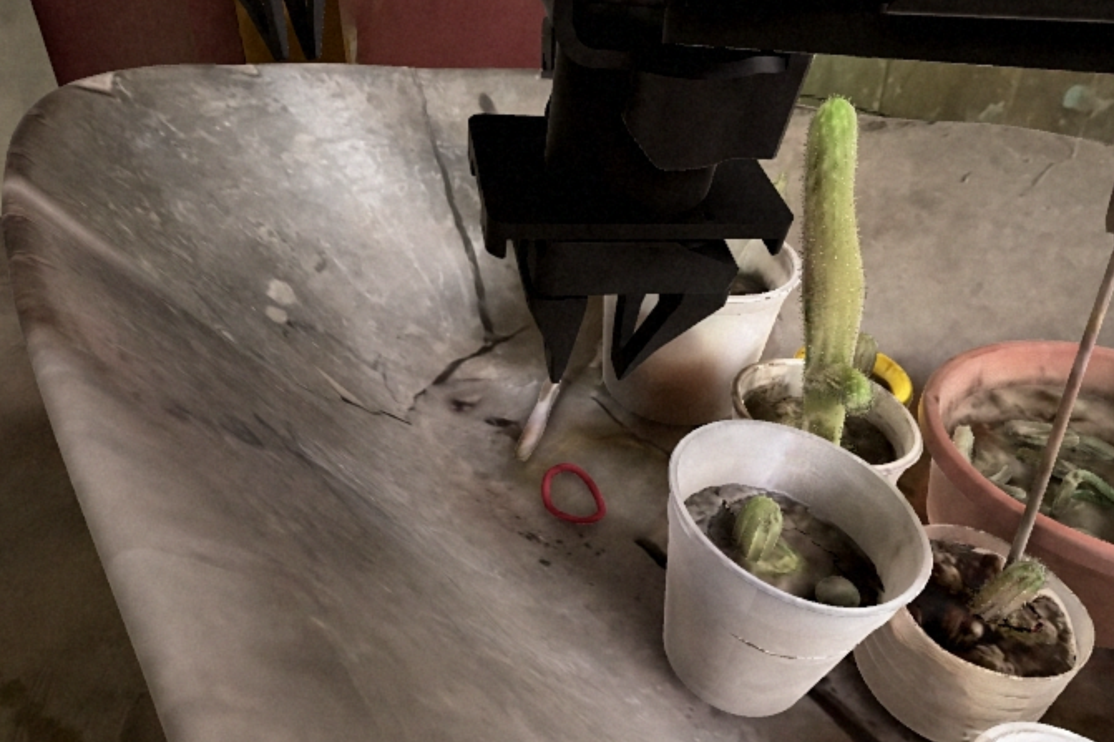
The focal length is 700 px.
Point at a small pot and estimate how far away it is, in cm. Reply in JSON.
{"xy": [995, 601], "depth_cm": 30.6}
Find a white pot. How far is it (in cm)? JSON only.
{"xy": [734, 591], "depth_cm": 25.8}
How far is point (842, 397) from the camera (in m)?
0.346
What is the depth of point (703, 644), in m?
0.293
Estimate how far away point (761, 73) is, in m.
0.192
